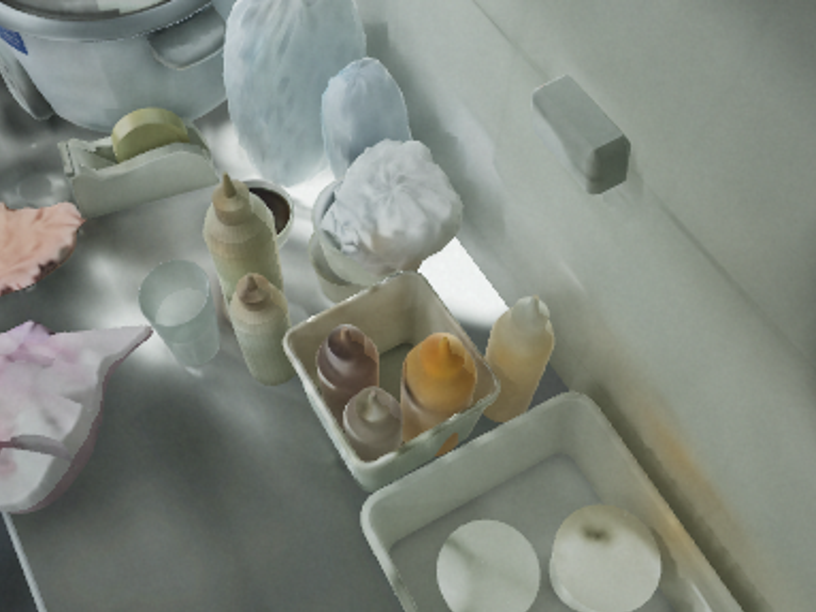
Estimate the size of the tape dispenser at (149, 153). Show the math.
Actual span ≈ 19.0 cm
Edge pixels: (66, 176), (206, 139)
Apparent span = √((206 − 66)² + (176 − 139)²) = 145 px
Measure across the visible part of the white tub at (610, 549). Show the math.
Actual span ≈ 10.9 cm
Edge pixels: (550, 558), (660, 558)
Apparent span = 660 − 550 = 110 px
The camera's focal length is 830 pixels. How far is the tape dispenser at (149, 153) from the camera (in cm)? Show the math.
Distance = focal length × actual span ÷ apparent span = 830 × 19.0 ÷ 145 = 108.8 cm
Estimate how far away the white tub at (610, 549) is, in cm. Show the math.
Distance = focal length × actual span ÷ apparent span = 830 × 10.9 ÷ 110 = 82.2 cm
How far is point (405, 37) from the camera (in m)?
0.950
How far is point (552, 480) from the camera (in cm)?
93.9
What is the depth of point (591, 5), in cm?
63.2
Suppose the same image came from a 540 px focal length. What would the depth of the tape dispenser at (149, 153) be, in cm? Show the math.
Distance = focal length × actual span ÷ apparent span = 540 × 19.0 ÷ 145 = 70.8 cm
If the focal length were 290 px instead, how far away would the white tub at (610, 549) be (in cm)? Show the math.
Distance = focal length × actual span ÷ apparent span = 290 × 10.9 ÷ 110 = 28.7 cm
